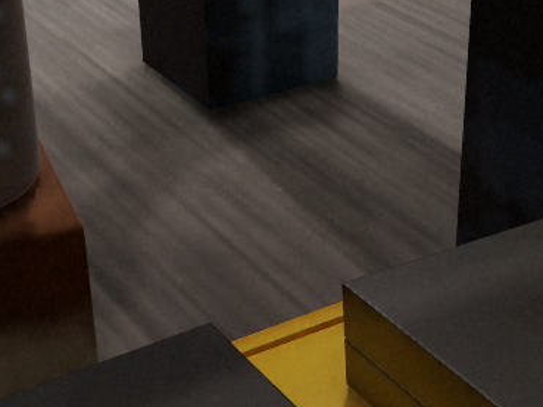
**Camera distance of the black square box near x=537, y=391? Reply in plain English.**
361 millimetres, roughly.

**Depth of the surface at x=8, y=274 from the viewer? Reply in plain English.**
That's 526 millimetres.

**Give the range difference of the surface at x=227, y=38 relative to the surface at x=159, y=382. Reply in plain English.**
764 millimetres more distance.

